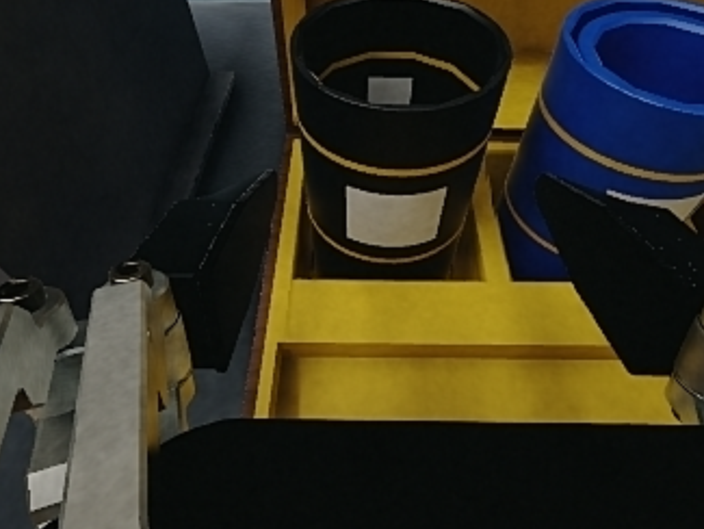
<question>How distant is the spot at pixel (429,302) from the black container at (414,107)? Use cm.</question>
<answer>roughly 7.5 cm</answer>
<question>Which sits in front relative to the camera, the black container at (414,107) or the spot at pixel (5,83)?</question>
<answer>the black container at (414,107)</answer>
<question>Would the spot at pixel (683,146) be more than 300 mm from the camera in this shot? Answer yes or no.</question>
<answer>no</answer>
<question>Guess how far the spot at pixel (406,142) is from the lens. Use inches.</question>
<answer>roughly 4.7 in</answer>
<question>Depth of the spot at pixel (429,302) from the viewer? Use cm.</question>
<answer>roughly 16.5 cm</answer>
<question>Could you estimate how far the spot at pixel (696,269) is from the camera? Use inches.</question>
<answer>roughly 2.9 in</answer>
